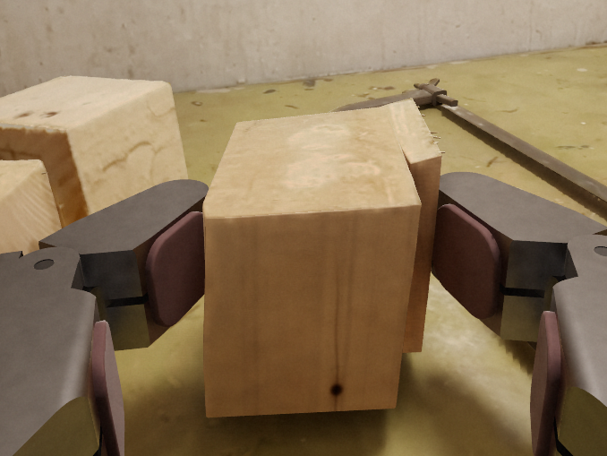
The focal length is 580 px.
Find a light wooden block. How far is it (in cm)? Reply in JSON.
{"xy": [351, 228], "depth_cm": 15.6}
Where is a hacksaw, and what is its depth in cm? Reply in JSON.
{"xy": [427, 93], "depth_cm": 48.4}
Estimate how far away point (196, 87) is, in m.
0.56
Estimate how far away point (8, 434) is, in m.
0.10
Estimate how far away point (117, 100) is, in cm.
29.4
